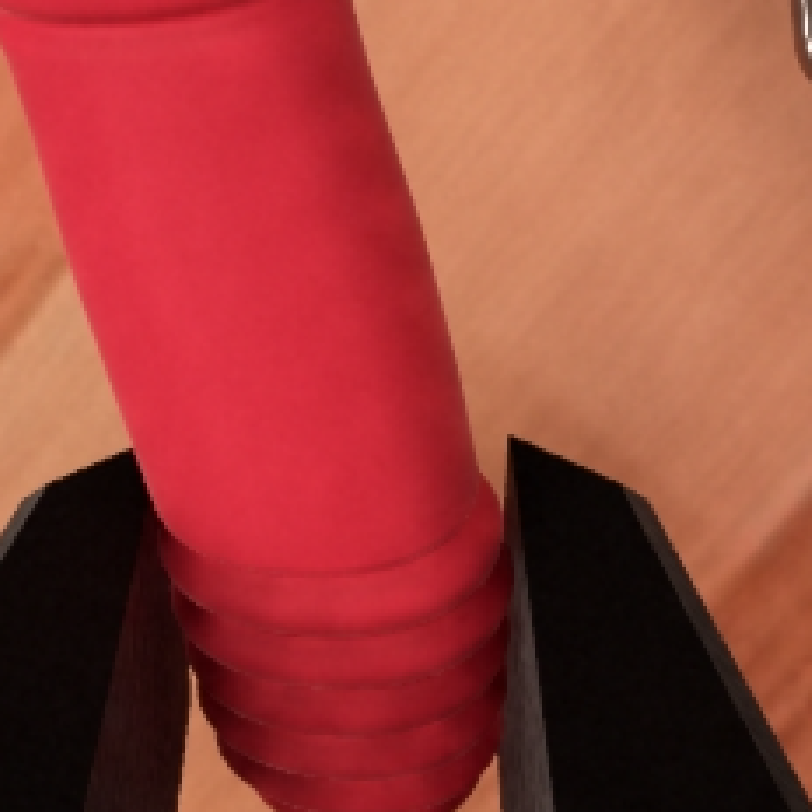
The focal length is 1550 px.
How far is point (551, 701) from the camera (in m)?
0.08
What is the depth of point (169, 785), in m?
0.11
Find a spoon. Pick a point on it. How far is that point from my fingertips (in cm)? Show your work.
Where the fingertips would meet: at (340, 568), depth ≈ 11.1 cm
Spoon: at (302, 498), depth ≈ 8.7 cm
Ahead = object depth − fingertip depth = 8.7 − 11.1 = -2.4 cm
Right of the fingertips ≈ -0.1 cm
Down from the fingertips ≈ -0.7 cm
Distance = √(ahead² + right² + down²) = √((-2.4)² + (-0.1)² + (-0.7)²) = 2.5 cm
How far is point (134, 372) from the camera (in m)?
0.09
